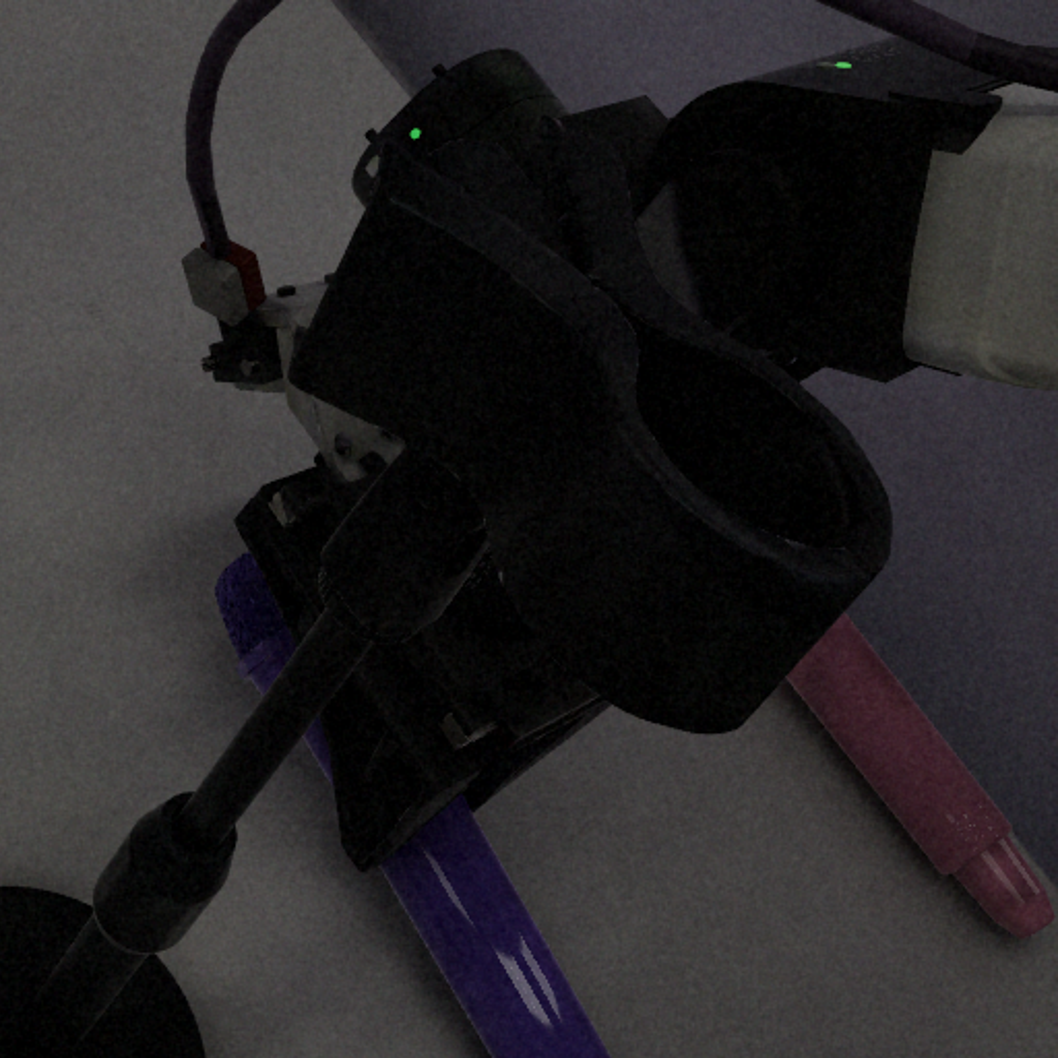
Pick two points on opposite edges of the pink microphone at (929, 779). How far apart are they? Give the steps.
Real size ≈ 3.2 cm
Opposite edges: (890, 811), (958, 758)
Size in pixels = √((958 - 890)² + (811 - 758)²) = 86 px
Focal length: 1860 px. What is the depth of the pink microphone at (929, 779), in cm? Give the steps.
Depth = focal length · real size / size in pixels = 1860 · 3.2 / 86 = 69.2 cm
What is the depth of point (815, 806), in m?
0.71
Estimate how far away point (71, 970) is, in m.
0.46
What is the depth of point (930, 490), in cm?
79.9
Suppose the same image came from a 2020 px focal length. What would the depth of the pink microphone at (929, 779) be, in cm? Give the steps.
Depth = focal length · real size / size in pixels = 2020 · 3.2 / 86 = 75.2 cm
